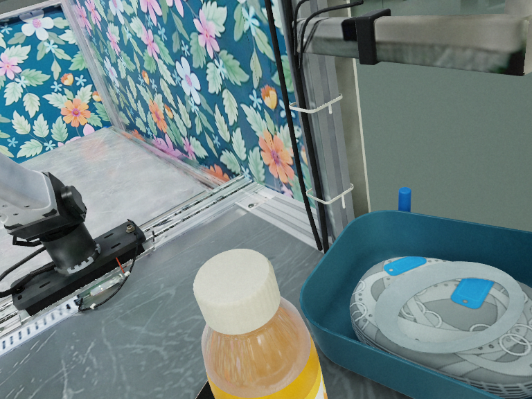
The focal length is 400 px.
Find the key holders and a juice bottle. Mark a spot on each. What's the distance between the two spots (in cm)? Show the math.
Key holders: pixel (418, 278), depth ~ 37.4 cm
Juice bottle: pixel (274, 335), depth ~ 19.2 cm
Offset across the image ~ 15.5 cm
Depth offset = 37.4 - 19.2 = 18.2 cm
Total distance = sqrt(offset across the image**2 + depth offset**2) = sqrt(15.5**2 + 18.2**2) = 23.9 cm
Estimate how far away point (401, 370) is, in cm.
29.2
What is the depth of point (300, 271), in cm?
47.5
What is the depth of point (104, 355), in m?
0.446
